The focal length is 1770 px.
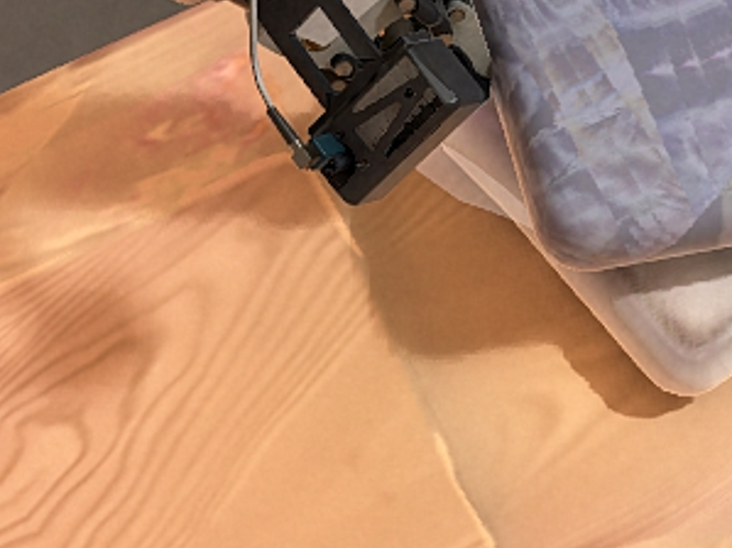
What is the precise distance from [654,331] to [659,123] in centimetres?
11.1

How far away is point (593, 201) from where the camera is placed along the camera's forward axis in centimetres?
77.2

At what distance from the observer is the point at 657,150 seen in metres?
0.778

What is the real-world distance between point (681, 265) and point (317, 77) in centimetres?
23.6

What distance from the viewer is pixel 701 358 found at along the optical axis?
83.3 cm

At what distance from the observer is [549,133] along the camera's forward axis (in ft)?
2.564

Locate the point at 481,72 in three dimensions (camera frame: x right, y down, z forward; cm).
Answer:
(5.3, -9.3, 81.0)

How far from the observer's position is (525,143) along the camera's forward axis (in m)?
0.790

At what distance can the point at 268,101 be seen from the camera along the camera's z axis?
2.247 ft

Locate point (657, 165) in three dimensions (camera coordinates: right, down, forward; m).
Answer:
(0.129, -0.048, 0.776)

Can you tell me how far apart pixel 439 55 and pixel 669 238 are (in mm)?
160

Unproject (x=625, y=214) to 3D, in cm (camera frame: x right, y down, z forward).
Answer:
(11.4, -2.6, 77.1)

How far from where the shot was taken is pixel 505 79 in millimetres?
798

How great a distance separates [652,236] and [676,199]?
0.064ft

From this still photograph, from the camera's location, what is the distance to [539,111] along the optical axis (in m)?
0.785

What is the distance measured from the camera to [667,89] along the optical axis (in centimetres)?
78.5
